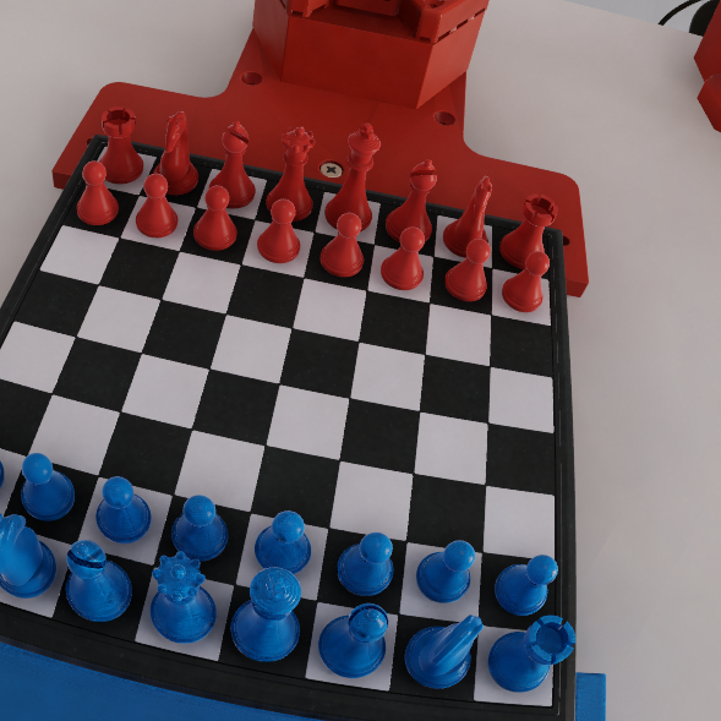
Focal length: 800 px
Of the two, the spot at pixel (x=501, y=475) and the blue pawn located at (x=290, y=536), the farther is the spot at pixel (x=501, y=475).
Comparing how far the blue knight located at (x=431, y=660) and the spot at pixel (x=632, y=691) are from the camera, the nearer is the blue knight located at (x=431, y=660).
The depth at the spot at pixel (x=39, y=512) is 20.3 centimetres.
Seen from the camera, the spot at pixel (x=89, y=563) lies at a depth of 17.5 centimetres.
The depth at the spot at pixel (x=638, y=244) is 33.1 centimetres.
Between the spot at pixel (x=6, y=672) and the spot at pixel (x=463, y=80), the one more in the foreground is the spot at pixel (x=6, y=672).
